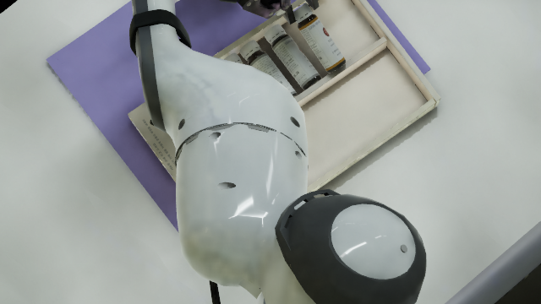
Seen from the camera, the white bottle at column 309, row 28 lies at a depth of 1.96 meters.
Seen from the camera, the spot at column 26, row 161 lies at a depth of 1.98 meters.
Seen from the camera, the spot at column 450, row 0 lies at a depth of 2.03 meters.
Seen from the camera, the spot at column 191, row 249 lies at a depth of 1.46 meters.
Seen from the camera, the spot at column 255, row 145 lies at a depth of 1.47 meters.
